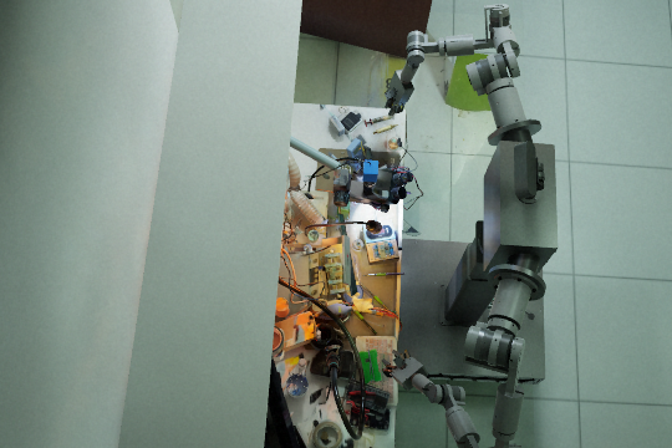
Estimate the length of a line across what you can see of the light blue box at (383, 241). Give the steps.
Real size ≈ 11.3 cm
Edge pixels: (365, 245), (395, 239)
Size in the image = √((395 − 365)² + (245 − 239)²) = 31 px
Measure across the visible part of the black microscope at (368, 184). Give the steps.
Real size ≈ 24.9 cm
Edge pixels: (333, 180), (405, 189)
Size in the image = √((405 − 333)² + (189 − 180)²) = 73 px
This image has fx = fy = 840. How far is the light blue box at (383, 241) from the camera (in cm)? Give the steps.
Depth = focal length × real size / size in the image = 840 × 11.3 / 31 = 306.2 cm
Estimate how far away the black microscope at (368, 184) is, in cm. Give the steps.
Depth = focal length × real size / size in the image = 840 × 24.9 / 73 = 286.5 cm
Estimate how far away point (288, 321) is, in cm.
299.6
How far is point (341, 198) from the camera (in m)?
2.913
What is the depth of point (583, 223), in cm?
414.3
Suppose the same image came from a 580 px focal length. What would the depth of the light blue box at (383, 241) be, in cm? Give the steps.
Depth = focal length × real size / size in the image = 580 × 11.3 / 31 = 211.4 cm
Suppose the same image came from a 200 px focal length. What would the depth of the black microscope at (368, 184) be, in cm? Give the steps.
Depth = focal length × real size / size in the image = 200 × 24.9 / 73 = 68.2 cm
